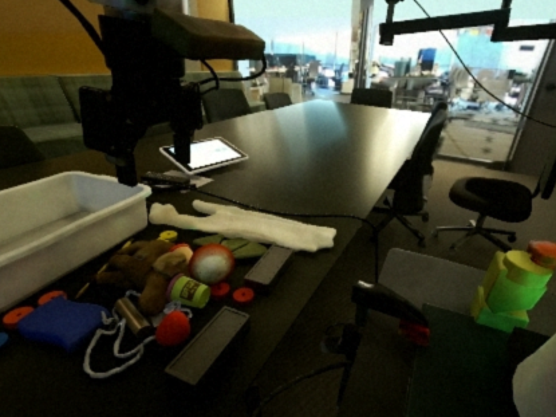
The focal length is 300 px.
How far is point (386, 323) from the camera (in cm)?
37.3
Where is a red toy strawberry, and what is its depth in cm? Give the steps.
Position in the image: (168, 330)
Edges: (172, 311), (172, 345)
Size in pixels = 345 - 311 = 34 px
Actual size ≈ 4.7 cm
Distance = focal length × actual size / size in pixels = 300 × 4.7 / 34 = 41.5 cm
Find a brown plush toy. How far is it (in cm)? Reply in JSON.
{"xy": [154, 260], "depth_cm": 53.2}
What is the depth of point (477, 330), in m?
0.357
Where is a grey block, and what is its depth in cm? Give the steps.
Position in the image: (276, 266)
Edges: (258, 260), (282, 277)
Size in pixels = √((282 - 258)² + (277 - 260)²) = 29 px
Actual size ≈ 5.8 cm
Distance = focal length × actual size / size in pixels = 300 × 5.8 / 29 = 60.0 cm
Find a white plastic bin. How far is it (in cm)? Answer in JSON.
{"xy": [70, 219], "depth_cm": 75.2}
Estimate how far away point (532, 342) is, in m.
0.291
